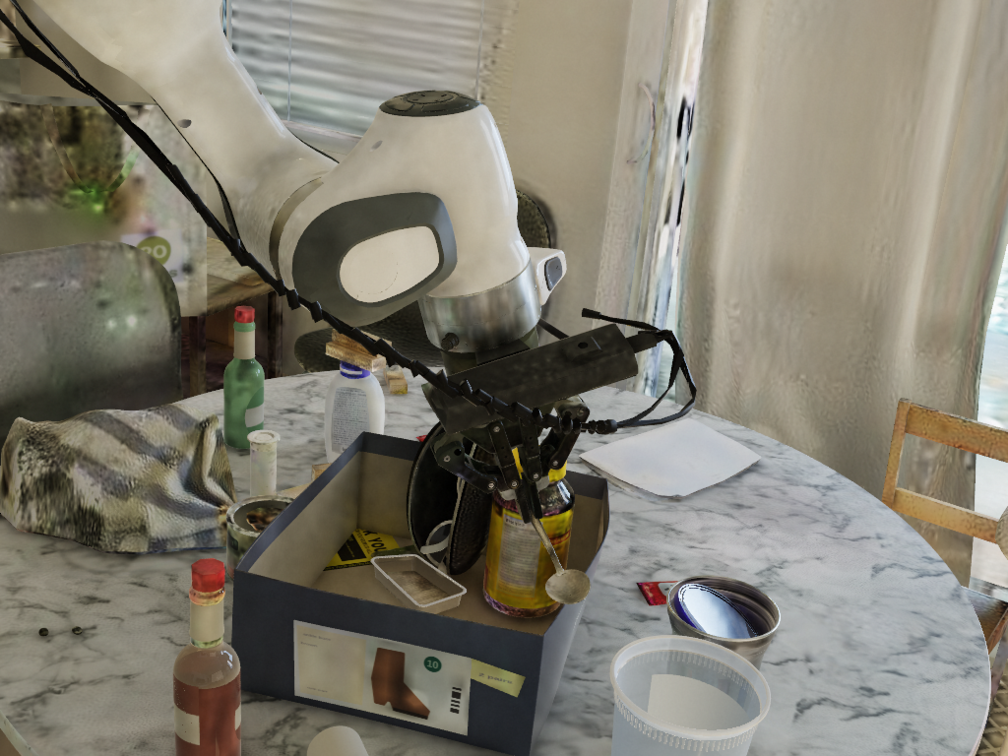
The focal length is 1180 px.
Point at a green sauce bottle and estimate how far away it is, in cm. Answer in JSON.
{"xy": [237, 391], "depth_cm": 142.8}
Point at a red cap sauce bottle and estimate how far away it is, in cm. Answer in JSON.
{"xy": [204, 725], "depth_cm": 89.3}
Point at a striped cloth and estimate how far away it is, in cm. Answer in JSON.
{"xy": [92, 484], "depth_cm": 120.8}
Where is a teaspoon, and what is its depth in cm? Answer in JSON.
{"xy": [579, 587], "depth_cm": 90.4}
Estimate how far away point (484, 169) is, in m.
0.793
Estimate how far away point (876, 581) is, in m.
1.295
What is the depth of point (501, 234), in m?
0.820
